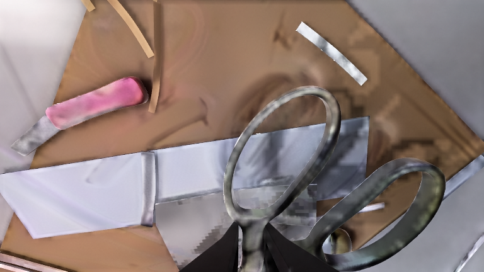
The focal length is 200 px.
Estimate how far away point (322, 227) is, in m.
0.124
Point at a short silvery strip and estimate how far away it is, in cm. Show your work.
Pixel: (350, 69)
Edges: (299, 25), (365, 81)
Size in the image = sqrt((365 - 299)^2 + (81 - 25)^2) = 87 px
Real size: about 5.8 cm
Depth = focal length * real size / size in the image = 200 * 5.8 / 87 = 13.3 cm
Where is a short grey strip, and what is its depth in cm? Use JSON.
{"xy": [150, 165], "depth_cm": 15.5}
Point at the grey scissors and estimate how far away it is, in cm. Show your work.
Pixel: (397, 236)
Edges: (353, 190), (402, 248)
Size in the image = sqrt((402 - 353)^2 + (248 - 190)^2) = 76 px
Real size: about 4.5 cm
Depth = focal length * real size / size in the image = 200 * 4.5 / 76 = 11.8 cm
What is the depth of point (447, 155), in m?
0.161
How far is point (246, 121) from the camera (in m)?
0.148
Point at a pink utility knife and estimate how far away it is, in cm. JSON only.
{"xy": [125, 94], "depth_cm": 13.1}
